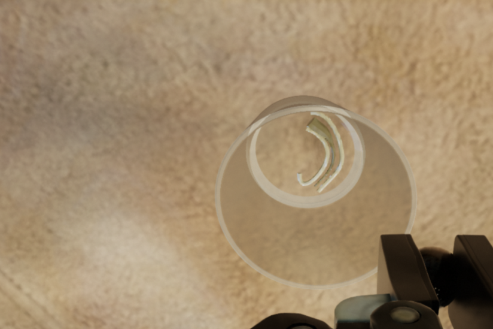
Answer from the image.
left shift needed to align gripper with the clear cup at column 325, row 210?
Yes.

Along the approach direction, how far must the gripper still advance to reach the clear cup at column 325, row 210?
0.064 m.

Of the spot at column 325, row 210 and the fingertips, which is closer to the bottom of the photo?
The fingertips.

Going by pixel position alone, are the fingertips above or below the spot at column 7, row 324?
Above.

